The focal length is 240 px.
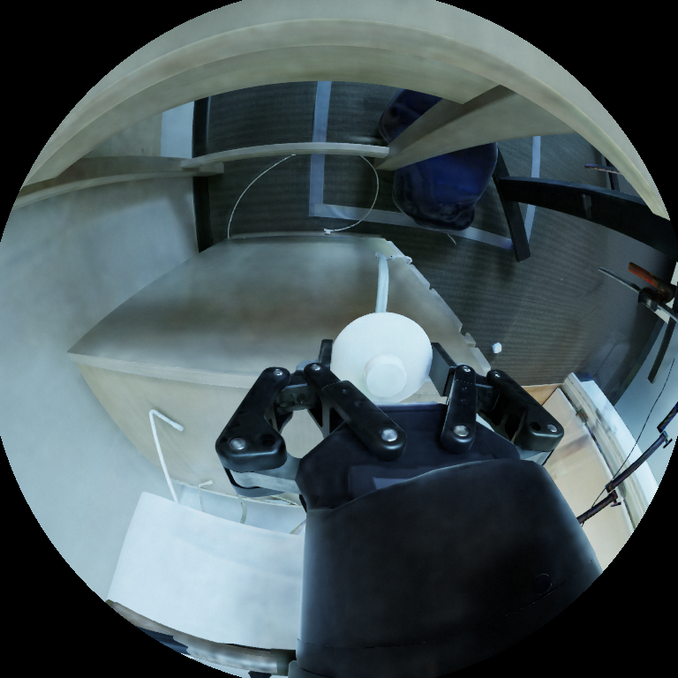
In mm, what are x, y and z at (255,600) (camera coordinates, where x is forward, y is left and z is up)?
(119, 77, -242)

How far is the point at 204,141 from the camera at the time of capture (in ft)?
1.861

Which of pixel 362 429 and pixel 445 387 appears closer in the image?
pixel 362 429

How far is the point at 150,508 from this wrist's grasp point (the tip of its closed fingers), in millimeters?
321

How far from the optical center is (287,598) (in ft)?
0.432

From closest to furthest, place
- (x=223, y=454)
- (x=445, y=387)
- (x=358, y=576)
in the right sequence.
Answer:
(x=358, y=576) < (x=223, y=454) < (x=445, y=387)

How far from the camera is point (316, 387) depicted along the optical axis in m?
0.105

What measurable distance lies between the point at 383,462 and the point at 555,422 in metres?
0.082

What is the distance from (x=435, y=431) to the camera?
8.1 cm

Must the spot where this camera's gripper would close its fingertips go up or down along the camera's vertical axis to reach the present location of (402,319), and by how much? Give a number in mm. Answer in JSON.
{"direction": "up", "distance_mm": 19}

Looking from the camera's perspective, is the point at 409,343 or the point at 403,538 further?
the point at 409,343

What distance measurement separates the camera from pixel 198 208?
2.190ft

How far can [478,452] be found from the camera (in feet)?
0.225

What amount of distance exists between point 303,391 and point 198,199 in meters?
0.882

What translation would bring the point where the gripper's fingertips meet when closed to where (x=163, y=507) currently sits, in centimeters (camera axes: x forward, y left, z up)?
(0.9, 23.1, -18.7)

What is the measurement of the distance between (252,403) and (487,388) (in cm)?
11.7

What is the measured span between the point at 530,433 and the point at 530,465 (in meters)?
0.050

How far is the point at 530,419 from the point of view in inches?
3.03

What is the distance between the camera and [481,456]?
6.7 centimetres

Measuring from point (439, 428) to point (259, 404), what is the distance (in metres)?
0.070

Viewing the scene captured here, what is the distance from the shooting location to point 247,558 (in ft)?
0.509

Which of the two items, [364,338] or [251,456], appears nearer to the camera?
[251,456]

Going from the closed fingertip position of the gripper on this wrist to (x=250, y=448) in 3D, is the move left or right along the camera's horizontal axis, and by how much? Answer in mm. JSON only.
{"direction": "left", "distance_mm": 57}

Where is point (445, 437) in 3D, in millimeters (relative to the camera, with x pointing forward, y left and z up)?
(71, -36, -33)

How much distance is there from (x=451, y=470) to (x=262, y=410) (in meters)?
0.070

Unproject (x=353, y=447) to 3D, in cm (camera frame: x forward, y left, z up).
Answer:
(7.5, -0.5, -3.6)

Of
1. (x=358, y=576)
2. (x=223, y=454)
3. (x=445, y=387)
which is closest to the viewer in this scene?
(x=358, y=576)
